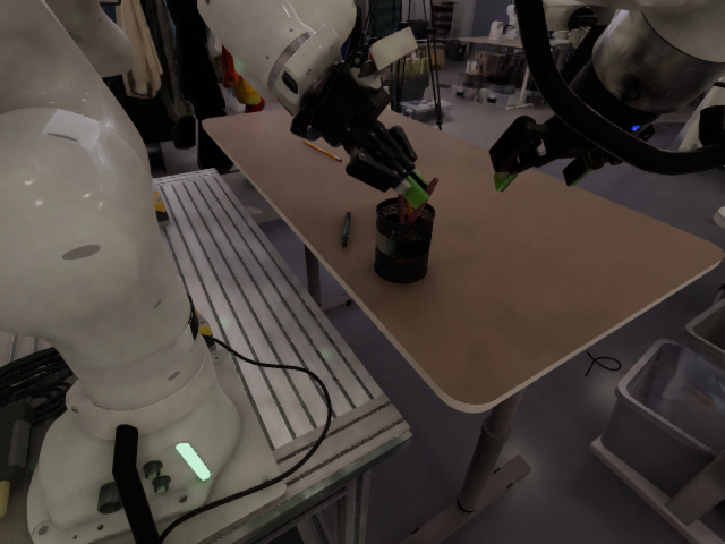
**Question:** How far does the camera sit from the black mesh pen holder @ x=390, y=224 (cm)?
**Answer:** 51.0 cm

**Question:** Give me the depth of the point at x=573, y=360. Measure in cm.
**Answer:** 159.2 cm

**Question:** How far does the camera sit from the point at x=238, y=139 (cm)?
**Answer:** 105.9 cm

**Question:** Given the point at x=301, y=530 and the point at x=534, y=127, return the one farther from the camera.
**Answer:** the point at x=301, y=530

